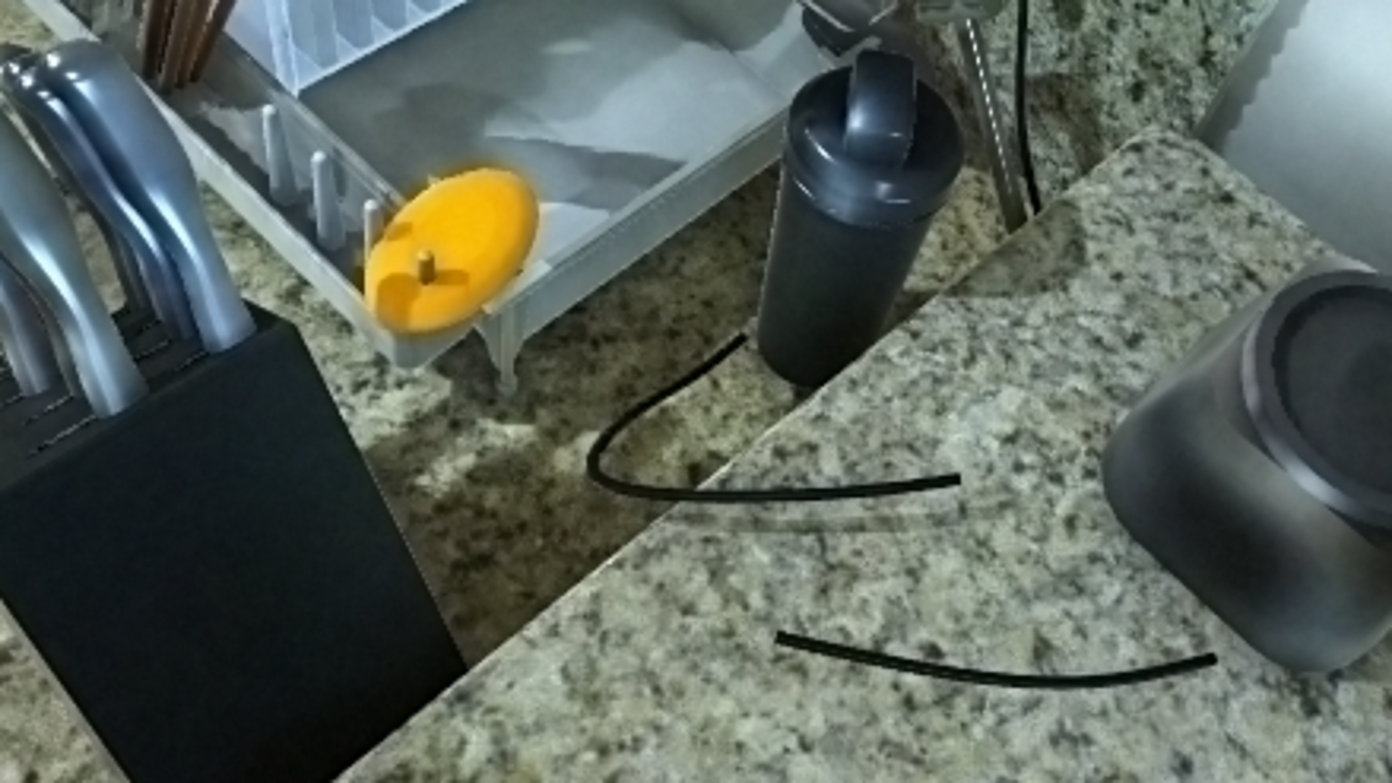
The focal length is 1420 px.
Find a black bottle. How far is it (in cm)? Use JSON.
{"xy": [895, 172], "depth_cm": 67.6}
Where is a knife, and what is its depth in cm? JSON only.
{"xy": [49, 239], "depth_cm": 48.1}
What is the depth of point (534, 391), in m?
0.791
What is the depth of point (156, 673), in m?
0.527
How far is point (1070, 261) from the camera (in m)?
0.779
